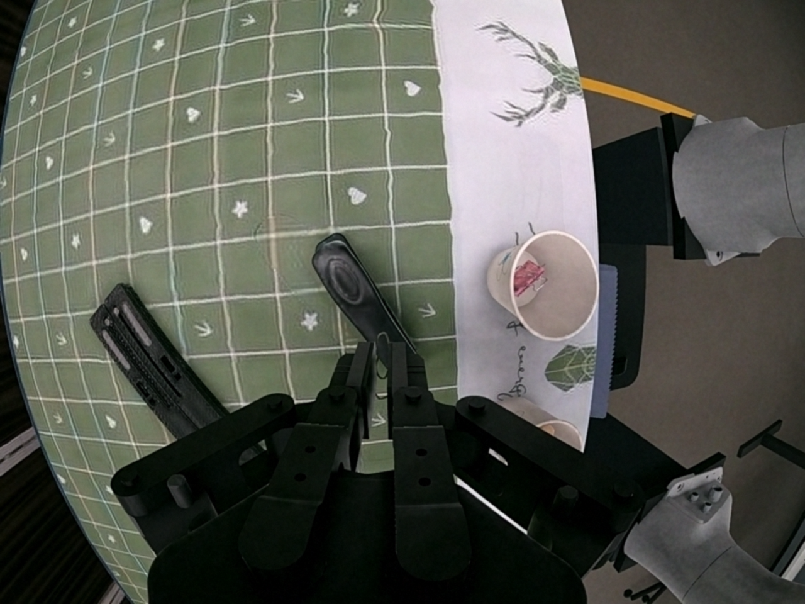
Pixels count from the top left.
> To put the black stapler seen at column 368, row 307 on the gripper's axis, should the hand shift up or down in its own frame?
Down.
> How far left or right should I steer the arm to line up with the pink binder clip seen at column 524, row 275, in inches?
Right: 4.5in.
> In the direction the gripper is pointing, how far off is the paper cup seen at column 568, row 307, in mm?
Roughly 121mm.
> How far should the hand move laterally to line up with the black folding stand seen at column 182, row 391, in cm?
Left: 19.0cm.
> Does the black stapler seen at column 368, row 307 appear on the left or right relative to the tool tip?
Left.
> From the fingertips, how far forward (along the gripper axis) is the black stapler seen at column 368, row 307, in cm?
Roughly 10.6cm.
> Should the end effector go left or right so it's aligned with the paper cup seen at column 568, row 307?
Right.
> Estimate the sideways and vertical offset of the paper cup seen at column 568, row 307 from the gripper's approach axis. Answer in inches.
Right: 5.5in and down: 0.7in.
